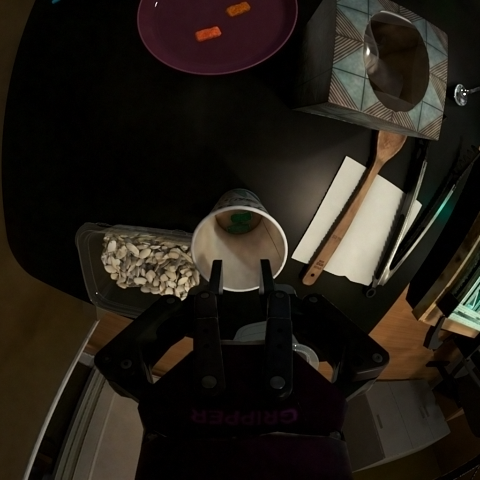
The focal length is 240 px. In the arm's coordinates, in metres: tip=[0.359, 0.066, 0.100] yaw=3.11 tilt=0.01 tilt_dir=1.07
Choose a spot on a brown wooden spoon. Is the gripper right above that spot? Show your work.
Brown wooden spoon: at (384, 149)
Where the gripper would land: (241, 205)
Error right in the image ~ 0.190 m
Error up in the image ~ 0.085 m
Image right, in the arm's axes = (cos(yaw), sin(yaw)) = (cos(3.11), sin(3.11)) = (-1.000, 0.032)
Image up, in the arm's axes = (-sin(yaw), cos(yaw)) = (-0.032, -1.000)
Move = error right * image right + error up * image up = 0.190 * (-1.000, 0.032) + 0.085 * (-0.032, -1.000) = (-0.193, -0.079) m
Goal = tip + move = (0.359, 0.066) + (-0.193, -0.079) = (0.166, -0.013) m
Length of the move = sqrt((-0.193)**2 + (-0.079)**2) = 0.209 m
Lined up (within 0.02 m)? 0.209 >= 0.02, so no
